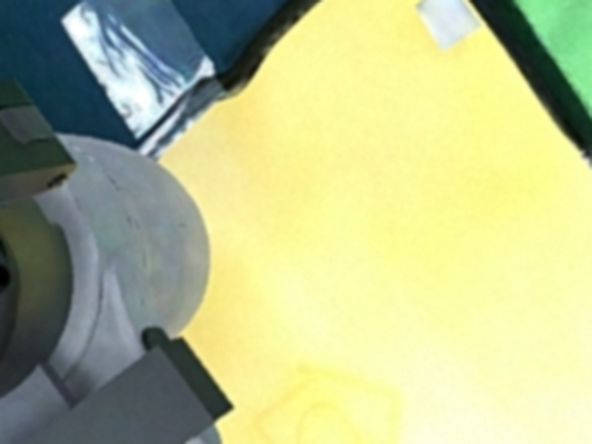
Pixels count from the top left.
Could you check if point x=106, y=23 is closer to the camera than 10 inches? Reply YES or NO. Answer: NO
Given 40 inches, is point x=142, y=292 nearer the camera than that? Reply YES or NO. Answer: YES
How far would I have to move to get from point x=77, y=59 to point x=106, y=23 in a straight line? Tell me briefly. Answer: Estimated: 0.9 inches.
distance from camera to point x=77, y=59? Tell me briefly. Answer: It's roughly 27.8 inches from the lens.
